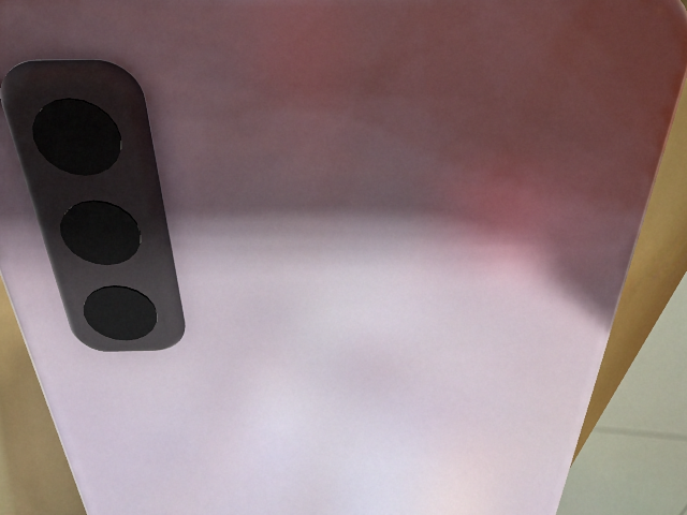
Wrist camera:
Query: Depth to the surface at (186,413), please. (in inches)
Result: 3.8
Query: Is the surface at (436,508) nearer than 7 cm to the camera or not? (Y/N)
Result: N
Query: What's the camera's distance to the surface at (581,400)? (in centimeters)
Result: 9.8
